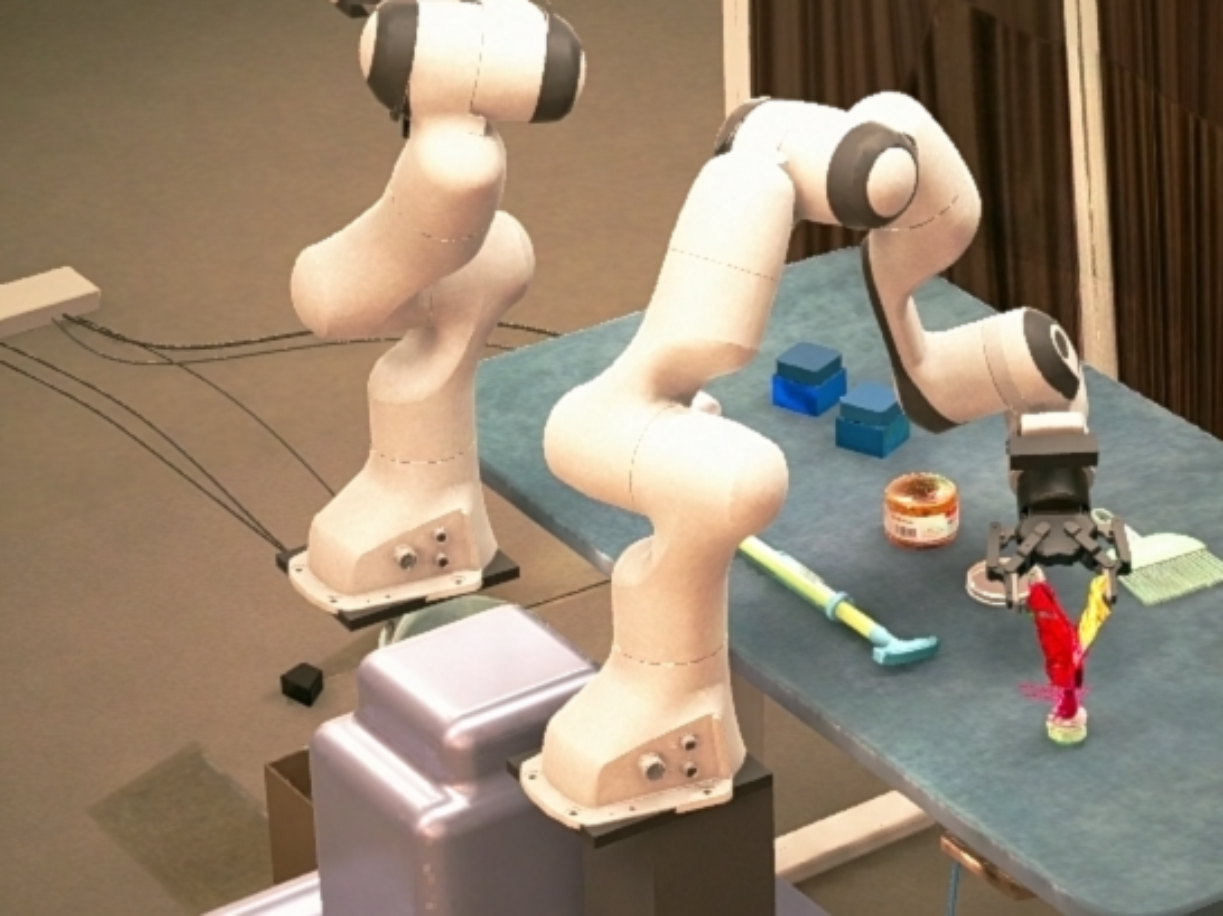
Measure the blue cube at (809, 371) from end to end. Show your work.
Actual size ≈ 8.9 cm
Endpoints: (809, 342), (809, 416)
Size in the image = 416 - 342 = 74 px
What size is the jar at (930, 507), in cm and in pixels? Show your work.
Actual size ≈ 7.8 cm
Endpoints: (885, 507), (958, 507)
Size in the image = 958 - 885 = 73 px
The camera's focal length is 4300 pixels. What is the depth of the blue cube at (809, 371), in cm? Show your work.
Depth = focal length * actual size / size in the image = 4300 * 8.9 / 74 = 517.2 cm
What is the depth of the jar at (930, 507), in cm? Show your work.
Depth = focal length * actual size / size in the image = 4300 * 7.8 / 73 = 459.5 cm
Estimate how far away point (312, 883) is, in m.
4.666
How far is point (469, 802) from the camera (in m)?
4.280
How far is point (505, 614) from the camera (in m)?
4.451
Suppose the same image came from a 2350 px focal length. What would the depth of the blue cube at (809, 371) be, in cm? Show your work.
Depth = focal length * actual size / size in the image = 2350 * 8.9 / 74 = 282.6 cm
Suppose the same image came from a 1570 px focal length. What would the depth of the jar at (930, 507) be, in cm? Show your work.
Depth = focal length * actual size / size in the image = 1570 * 7.8 / 73 = 167.8 cm
